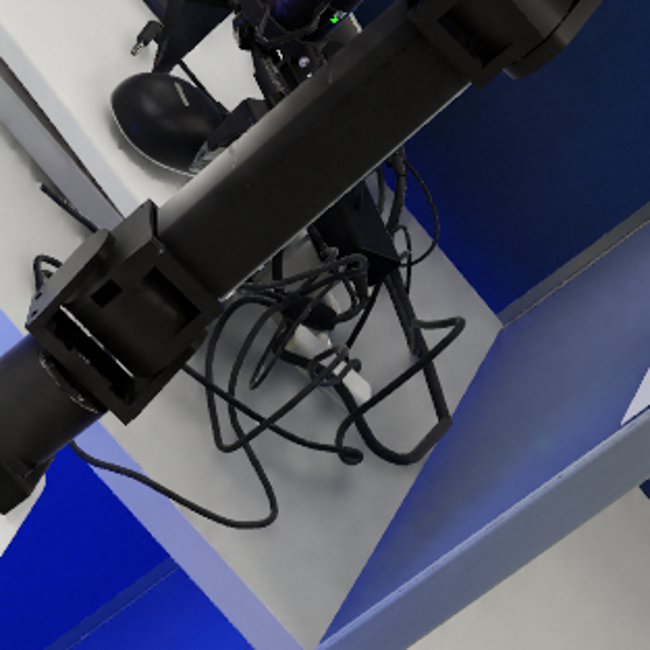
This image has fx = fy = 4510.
* **deeper object, the spot at (561,503) vs the spot at (513,183):** spot at (513,183)
* **deeper object, the spot at (206,221) vs the spot at (611,142):** spot at (611,142)
* **deeper object, the spot at (385,256) vs the spot at (254,156):** spot at (385,256)
* **depth of the mouse at (158,119) (m):** 2.72
* **the spot at (495,395) depth (m):** 2.98
